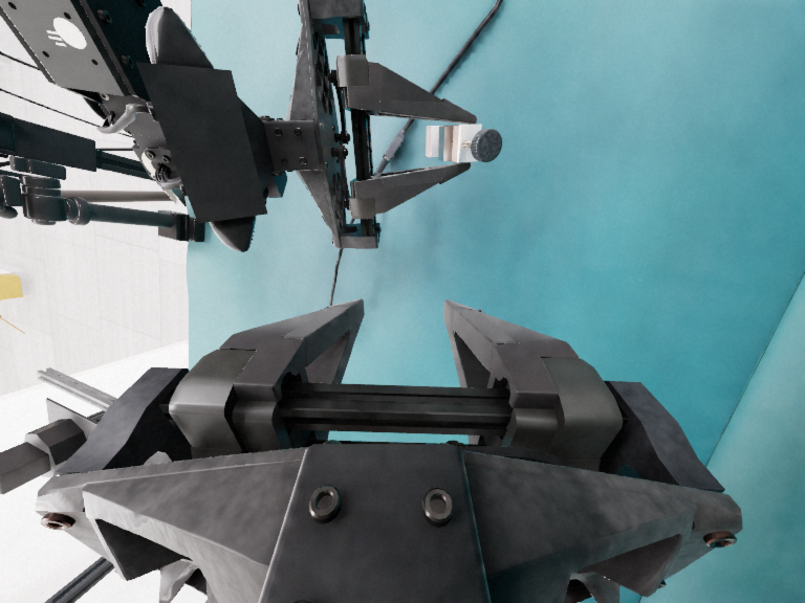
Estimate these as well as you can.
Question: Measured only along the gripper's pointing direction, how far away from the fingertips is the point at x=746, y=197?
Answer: Approximately 124 mm.

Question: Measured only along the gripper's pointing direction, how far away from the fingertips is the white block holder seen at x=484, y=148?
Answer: Approximately 68 mm.

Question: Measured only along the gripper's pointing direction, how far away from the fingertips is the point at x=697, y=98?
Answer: Approximately 167 mm.

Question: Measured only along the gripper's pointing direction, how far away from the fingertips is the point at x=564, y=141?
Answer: Approximately 183 mm.

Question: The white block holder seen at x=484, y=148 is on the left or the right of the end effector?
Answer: I'm going with right.

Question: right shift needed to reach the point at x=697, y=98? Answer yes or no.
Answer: Yes

